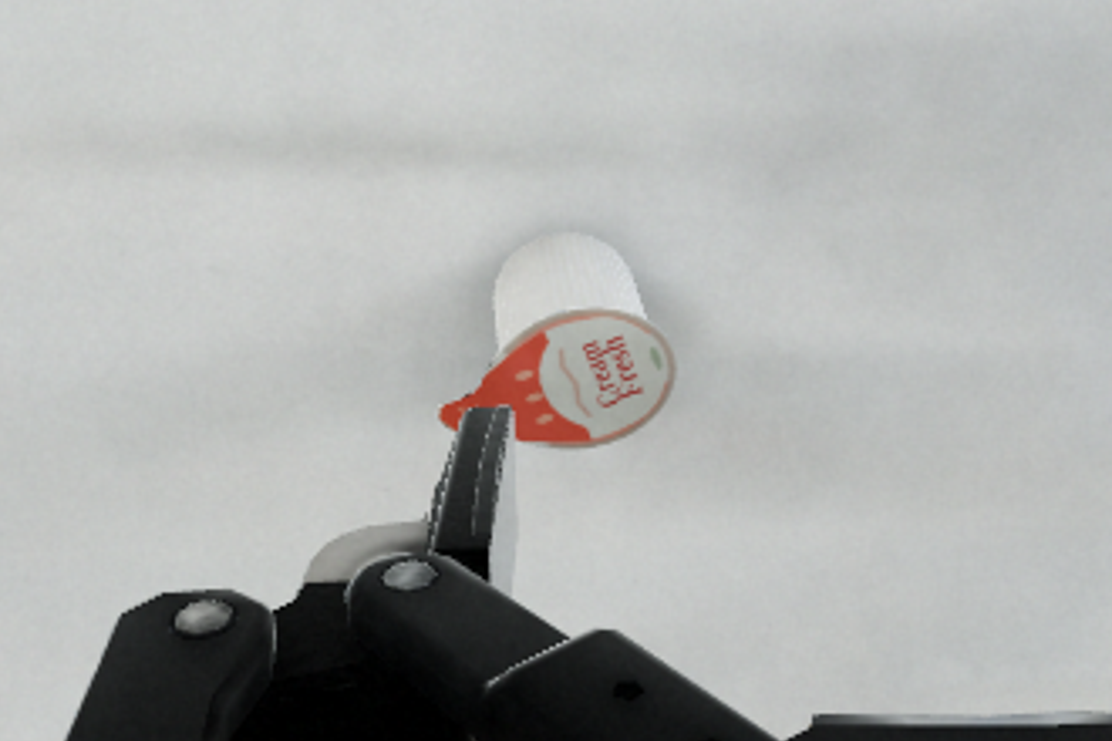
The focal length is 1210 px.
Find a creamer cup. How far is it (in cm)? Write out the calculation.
Pixel: (594, 368)
Opposite edges: (532, 444), (620, 259)
Apparent size = √((620 - 532)² + (444 - 259)²) = 205 px
True size ≈ 3.9 cm
Distance from the camera = focal length · true size / apparent size = 1210 · 3.9 / 205 = 23.0 cm
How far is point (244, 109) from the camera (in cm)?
20.5
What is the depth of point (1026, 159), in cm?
24.4
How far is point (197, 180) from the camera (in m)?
0.212
